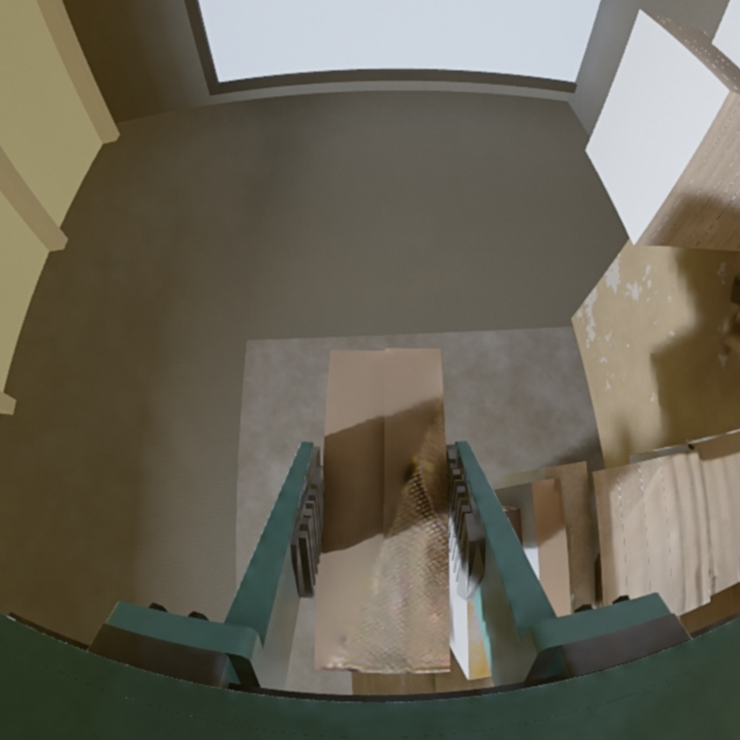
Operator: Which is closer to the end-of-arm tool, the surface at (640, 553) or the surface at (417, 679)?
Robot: the surface at (640, 553)
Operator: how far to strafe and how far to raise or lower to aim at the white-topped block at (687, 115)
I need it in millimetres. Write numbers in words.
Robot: right: two hundred fifty-five millimetres and up: one hundred eighty-four millimetres
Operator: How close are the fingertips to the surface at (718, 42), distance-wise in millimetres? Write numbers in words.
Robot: four hundred seven millimetres
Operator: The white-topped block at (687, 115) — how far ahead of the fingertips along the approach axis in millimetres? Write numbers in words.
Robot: one hundred seventy-four millimetres
